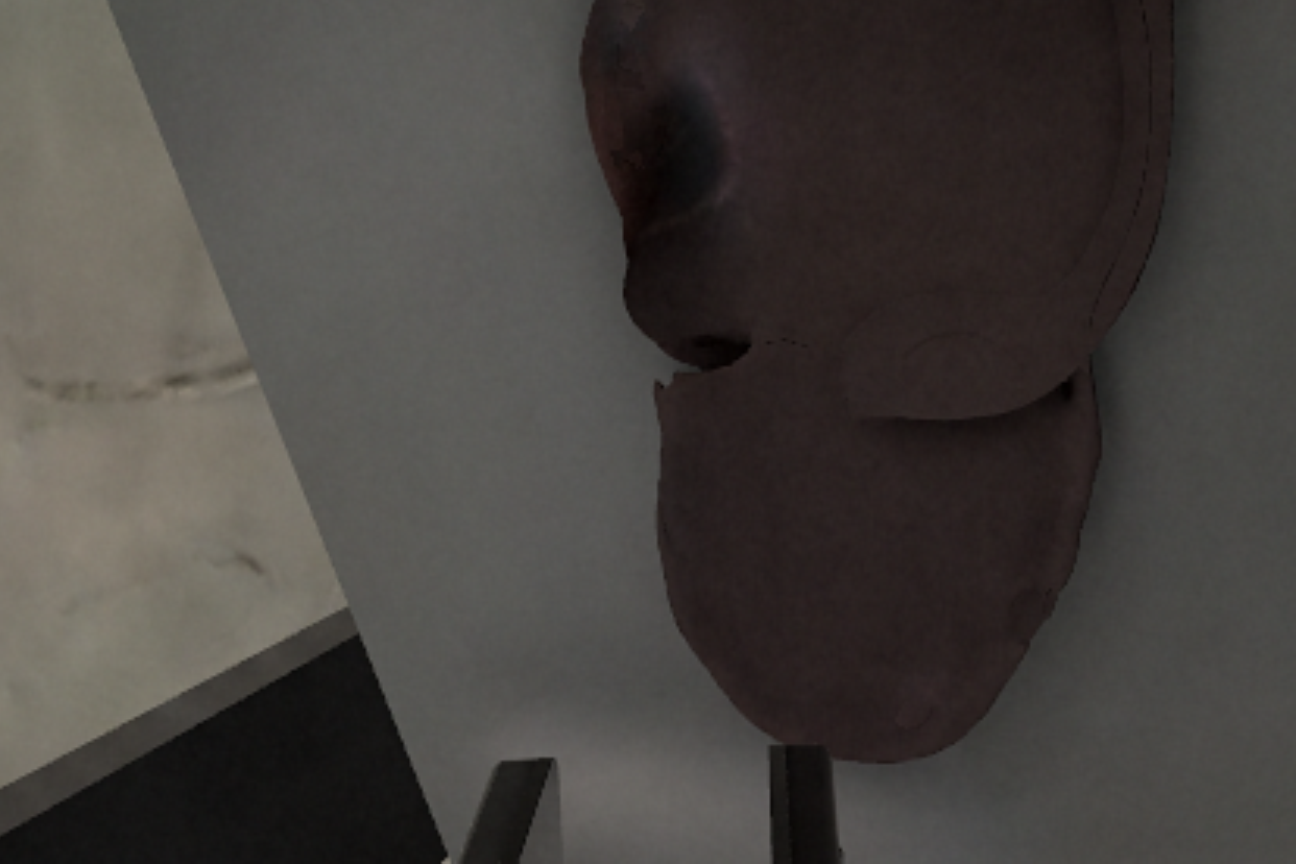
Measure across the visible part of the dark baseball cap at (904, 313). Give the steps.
Physical span ~ 12.4 cm
Opposite edges: (629, 313), (1120, 313)
Apparent span = 1120 - 629 = 491 px
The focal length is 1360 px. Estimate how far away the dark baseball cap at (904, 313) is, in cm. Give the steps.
Depth = focal length * physical span / apparent span = 1360 * 12.4 / 491 = 34.3 cm
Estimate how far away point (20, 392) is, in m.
1.393
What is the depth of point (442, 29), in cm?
38.4
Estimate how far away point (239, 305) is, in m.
0.417
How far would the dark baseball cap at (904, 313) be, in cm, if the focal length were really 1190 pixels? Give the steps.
Depth = focal length * physical span / apparent span = 1190 * 12.4 / 491 = 30.1 cm
